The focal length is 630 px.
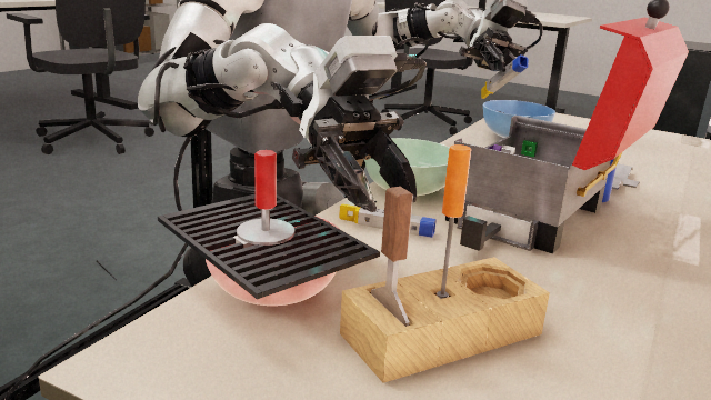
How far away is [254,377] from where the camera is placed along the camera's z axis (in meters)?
0.472

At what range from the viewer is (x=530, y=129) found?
865 millimetres

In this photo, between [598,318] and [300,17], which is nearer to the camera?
[598,318]

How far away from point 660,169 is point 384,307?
0.722 metres

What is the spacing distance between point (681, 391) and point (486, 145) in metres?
0.667

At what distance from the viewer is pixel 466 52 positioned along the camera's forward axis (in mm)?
1024

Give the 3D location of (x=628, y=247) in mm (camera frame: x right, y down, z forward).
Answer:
(319, 55, 731)

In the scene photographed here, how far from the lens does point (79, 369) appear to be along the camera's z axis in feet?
1.538

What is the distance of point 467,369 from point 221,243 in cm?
23.1

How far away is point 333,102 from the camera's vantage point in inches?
19.86

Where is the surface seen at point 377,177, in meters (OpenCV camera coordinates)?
(0.028, -0.030, 0.822)

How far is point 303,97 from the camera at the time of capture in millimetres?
540

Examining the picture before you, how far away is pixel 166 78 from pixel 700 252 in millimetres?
628

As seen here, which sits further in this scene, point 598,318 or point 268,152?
point 598,318

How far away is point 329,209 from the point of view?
2.583 ft

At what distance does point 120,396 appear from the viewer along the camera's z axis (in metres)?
0.444

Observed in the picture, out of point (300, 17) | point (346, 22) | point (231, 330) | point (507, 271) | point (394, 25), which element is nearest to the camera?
point (231, 330)
